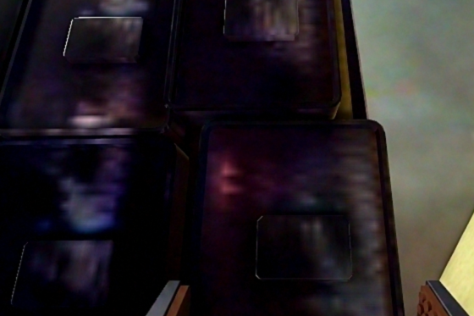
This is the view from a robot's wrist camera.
Question: is the point at (121, 163) left of the jaws
Return a boolean.
Answer: true

Question: Test item: indicate whether the point at (176, 86) is located left or right of the gripper.
Answer: left

Question: How far ahead of the fingertips is the point at (176, 86), measured along the gripper's pointing direction in inches? Digits only.
Answer: 1.2

Question: Forward distance along the gripper's pointing direction, fingertips to the point at (168, 33) in inches? Digits only.
Answer: 1.9

Question: What's the planar correction from the current tool axis to the point at (168, 33) in inches? Digits only. Positive means right and down.
Answer: -2.3, -3.7

